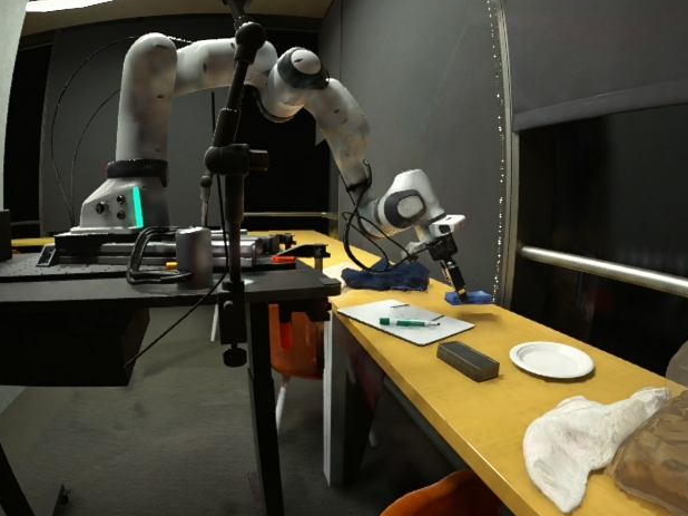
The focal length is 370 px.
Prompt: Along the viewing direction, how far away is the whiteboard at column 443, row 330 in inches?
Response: About 32 inches.

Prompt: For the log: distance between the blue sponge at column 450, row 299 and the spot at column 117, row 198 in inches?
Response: About 31 inches.

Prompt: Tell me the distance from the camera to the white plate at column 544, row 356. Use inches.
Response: About 26 inches.

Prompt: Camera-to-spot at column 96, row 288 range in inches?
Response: About 19 inches.

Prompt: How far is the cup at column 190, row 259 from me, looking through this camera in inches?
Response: About 19 inches.

